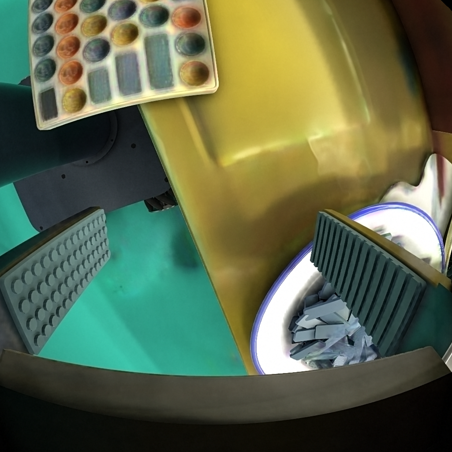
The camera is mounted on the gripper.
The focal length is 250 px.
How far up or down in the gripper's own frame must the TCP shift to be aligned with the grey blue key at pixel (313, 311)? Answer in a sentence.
Go 0.073 m down.
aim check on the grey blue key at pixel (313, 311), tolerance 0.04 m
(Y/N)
N
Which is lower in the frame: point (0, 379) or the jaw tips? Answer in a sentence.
Point (0, 379) is lower in the frame.
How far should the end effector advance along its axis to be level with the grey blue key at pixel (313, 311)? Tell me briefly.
Still 0.031 m.
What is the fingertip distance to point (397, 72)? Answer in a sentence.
Point (397, 72) is 0.191 m away.
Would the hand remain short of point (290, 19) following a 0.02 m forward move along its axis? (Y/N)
Y
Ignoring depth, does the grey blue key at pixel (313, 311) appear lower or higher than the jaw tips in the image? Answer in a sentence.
The grey blue key at pixel (313, 311) is lower in the image.
